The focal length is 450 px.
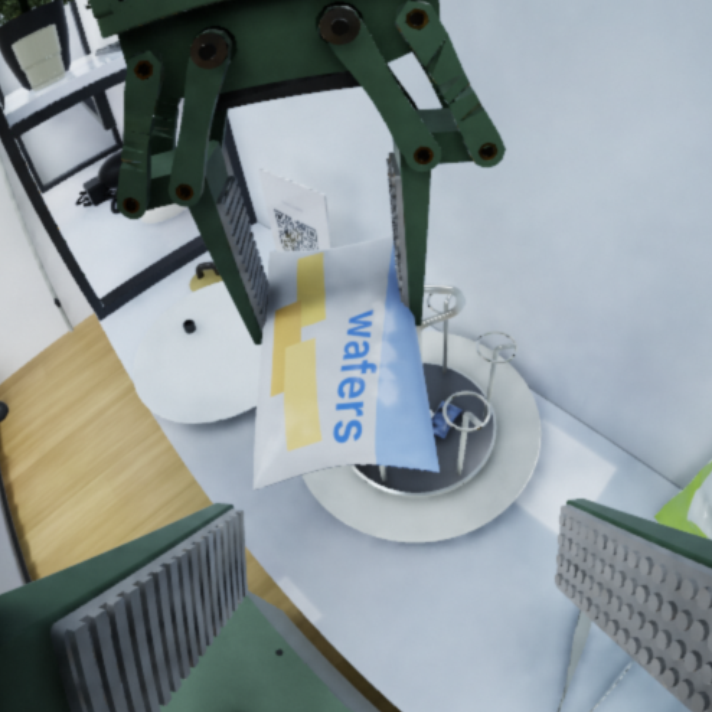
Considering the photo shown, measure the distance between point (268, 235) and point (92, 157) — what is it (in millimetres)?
1135

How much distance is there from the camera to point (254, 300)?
0.171 m

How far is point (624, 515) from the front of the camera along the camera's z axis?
76 millimetres

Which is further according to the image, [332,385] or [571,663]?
[571,663]

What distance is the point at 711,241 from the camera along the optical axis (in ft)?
0.823

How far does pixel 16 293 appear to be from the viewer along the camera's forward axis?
4.771 ft

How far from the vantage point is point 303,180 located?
64.7 centimetres

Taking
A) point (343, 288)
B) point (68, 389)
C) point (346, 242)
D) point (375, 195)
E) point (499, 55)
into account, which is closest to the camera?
point (343, 288)

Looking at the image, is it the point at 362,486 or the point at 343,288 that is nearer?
the point at 343,288

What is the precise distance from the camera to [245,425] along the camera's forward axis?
1.801 ft

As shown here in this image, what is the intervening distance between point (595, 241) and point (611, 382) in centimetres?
16.0

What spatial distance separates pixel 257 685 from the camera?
56.4 cm

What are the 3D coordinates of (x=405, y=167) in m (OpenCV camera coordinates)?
(0.015, -0.058, 0.131)

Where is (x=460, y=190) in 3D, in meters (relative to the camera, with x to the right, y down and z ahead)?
(0.106, -0.168, 0.428)

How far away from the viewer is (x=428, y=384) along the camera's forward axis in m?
0.524

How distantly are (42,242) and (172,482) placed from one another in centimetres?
110.5

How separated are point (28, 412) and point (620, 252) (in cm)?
188.9
